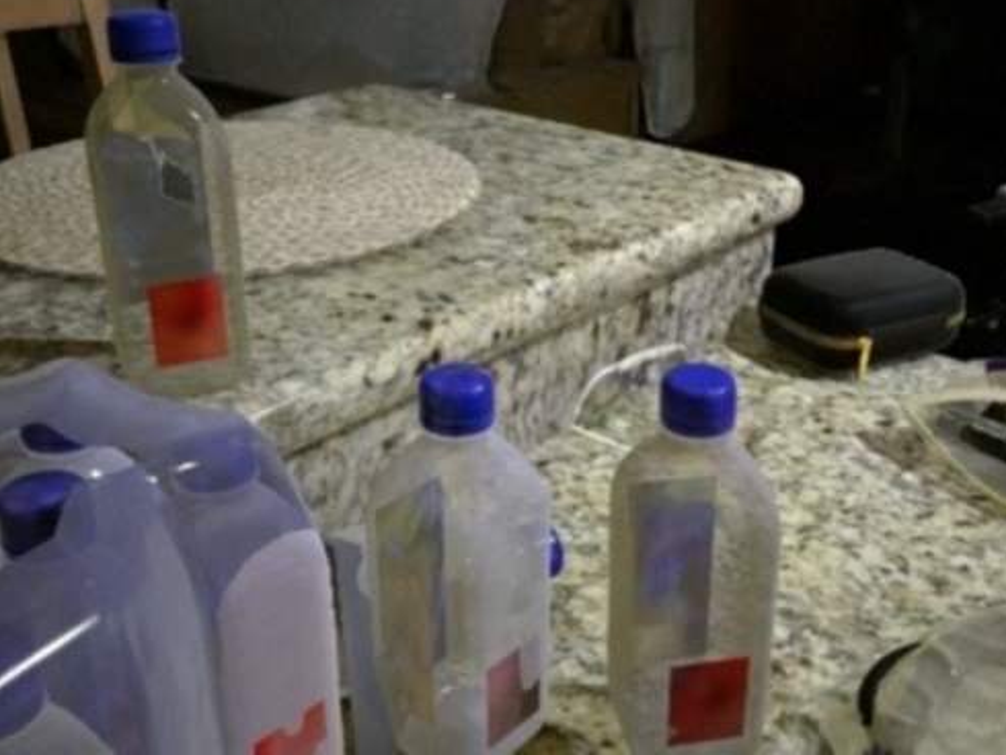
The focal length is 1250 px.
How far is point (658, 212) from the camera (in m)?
0.886
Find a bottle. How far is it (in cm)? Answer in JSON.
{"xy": [200, 296], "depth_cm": 59.6}
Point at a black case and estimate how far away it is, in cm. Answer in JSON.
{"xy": [807, 308], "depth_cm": 90.2}
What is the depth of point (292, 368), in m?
0.649
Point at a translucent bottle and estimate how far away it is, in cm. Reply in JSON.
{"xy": [662, 591], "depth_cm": 50.0}
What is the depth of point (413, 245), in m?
0.820
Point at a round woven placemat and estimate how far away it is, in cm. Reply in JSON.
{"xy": [345, 183], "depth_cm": 92.5}
